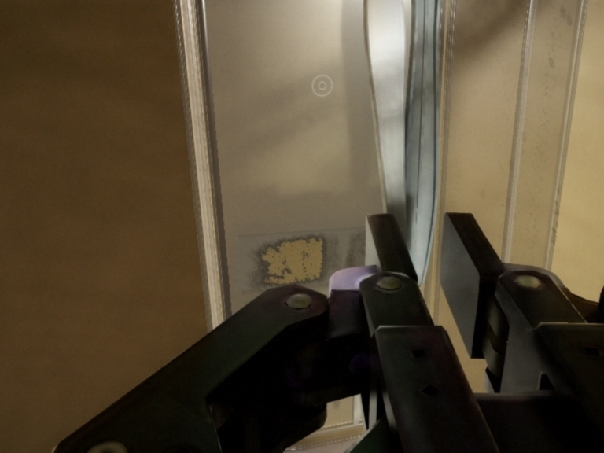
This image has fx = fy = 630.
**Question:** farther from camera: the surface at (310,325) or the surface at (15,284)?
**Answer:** the surface at (15,284)

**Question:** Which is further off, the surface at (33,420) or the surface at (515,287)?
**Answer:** the surface at (33,420)

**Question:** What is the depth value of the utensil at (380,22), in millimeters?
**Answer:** 161mm

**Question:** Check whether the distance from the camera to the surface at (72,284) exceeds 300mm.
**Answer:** nope

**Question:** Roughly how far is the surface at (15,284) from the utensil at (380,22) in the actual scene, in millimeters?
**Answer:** 121mm

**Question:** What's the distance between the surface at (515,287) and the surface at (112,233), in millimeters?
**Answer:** 109mm

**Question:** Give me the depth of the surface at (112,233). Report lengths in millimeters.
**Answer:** 177mm

